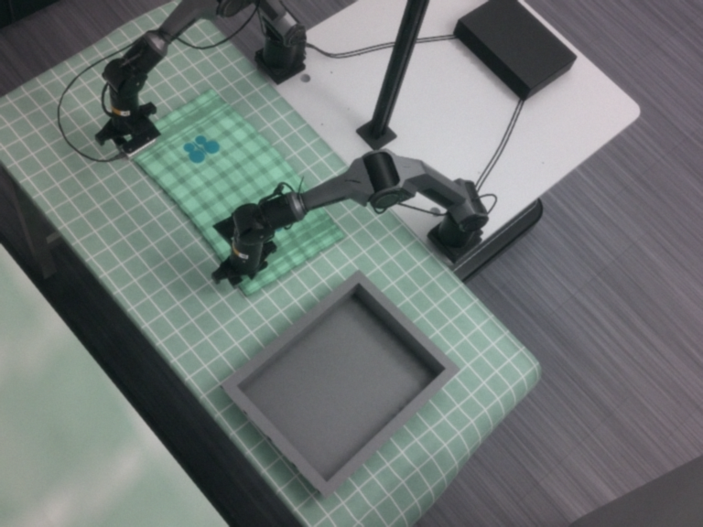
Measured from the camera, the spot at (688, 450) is 2.71 m away.
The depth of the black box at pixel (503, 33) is 2.26 m.
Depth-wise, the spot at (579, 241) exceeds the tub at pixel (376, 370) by 1.12 m.
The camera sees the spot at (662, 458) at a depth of 2.68 m.
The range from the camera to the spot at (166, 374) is 2.56 m.
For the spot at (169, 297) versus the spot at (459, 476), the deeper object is the spot at (459, 476).
